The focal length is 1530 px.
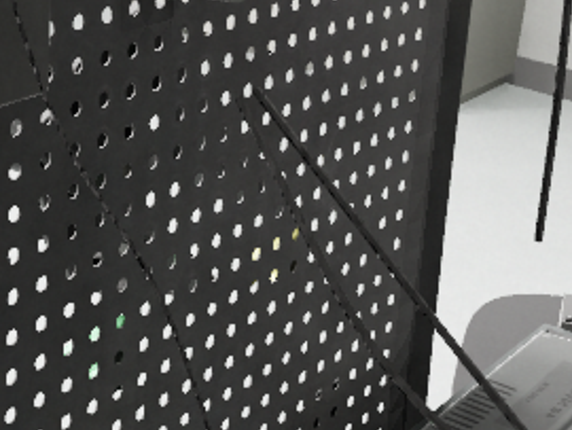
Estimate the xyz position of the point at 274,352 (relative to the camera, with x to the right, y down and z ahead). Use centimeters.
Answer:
(-0.6, 6.5, 72.3)

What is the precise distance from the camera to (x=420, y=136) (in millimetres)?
788

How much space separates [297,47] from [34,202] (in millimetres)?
172

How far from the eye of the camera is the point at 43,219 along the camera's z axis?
1.807ft

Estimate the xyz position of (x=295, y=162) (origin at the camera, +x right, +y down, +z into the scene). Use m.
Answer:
(0.004, -0.024, 0.694)

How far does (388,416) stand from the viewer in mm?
842

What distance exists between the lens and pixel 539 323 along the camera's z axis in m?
1.964

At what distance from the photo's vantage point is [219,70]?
2.044 ft

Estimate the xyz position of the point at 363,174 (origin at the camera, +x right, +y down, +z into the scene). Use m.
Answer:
(0.038, -0.020, 0.750)

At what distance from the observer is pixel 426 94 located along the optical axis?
30.76 inches

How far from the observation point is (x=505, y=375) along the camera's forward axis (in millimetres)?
811

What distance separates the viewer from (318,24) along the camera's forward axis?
2.229 ft

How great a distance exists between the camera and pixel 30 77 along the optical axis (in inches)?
17.94

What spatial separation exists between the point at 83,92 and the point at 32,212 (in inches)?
1.87
